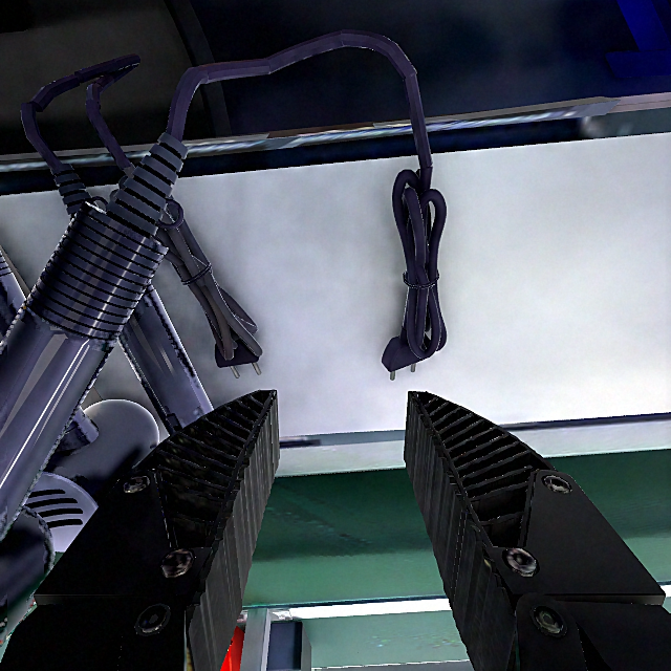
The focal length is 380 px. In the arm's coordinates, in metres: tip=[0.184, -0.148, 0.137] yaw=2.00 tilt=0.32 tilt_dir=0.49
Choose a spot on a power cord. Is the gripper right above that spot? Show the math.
Power cord: pixel (125, 66)
Where the gripper would land: (333, 241)
Gap right in the image: about -0.141 m
Gap up in the image: about 0.093 m
Image right, in the arm's axes = (cos(yaw), sin(yaw)) = (cos(2.00), sin(2.00)) = (-0.416, 0.909)
Image up, in the arm's axes = (-sin(yaw), cos(yaw)) = (-0.909, -0.416)
Move = gap right * image right + gap up * image up = -0.141 * (-0.416, 0.909) + 0.093 * (-0.909, -0.416) = (-0.026, -0.167) m
New position = tip + move = (0.184, -0.148) + (-0.026, -0.167) = (0.158, -0.315) m
Distance to move = sqrt((-0.026)^2 + (-0.167)^2) = 0.169 m
Lined up (within 0.02 m)? 0.169 >= 0.02, so no
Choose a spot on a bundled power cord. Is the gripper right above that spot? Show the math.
Bundled power cord: pixel (194, 262)
Where the gripper would land: (333, 241)
Gap right in the image: about -0.088 m
Gap up in the image: about -0.004 m
Image right, in the arm's axes = (cos(yaw), sin(yaw)) = (cos(2.00), sin(2.00)) = (-0.416, 0.909)
Image up, in the arm's axes = (-sin(yaw), cos(yaw)) = (-0.909, -0.416)
Move = gap right * image right + gap up * image up = -0.088 * (-0.416, 0.909) + (-0.004) * (-0.909, -0.416) = (0.040, -0.078) m
New position = tip + move = (0.184, -0.148) + (0.040, -0.078) = (0.224, -0.226) m
Distance to move = sqrt(0.040^2 + (-0.078)^2) = 0.088 m
Lined up (within 0.02 m)? 0.088 >= 0.02, so no
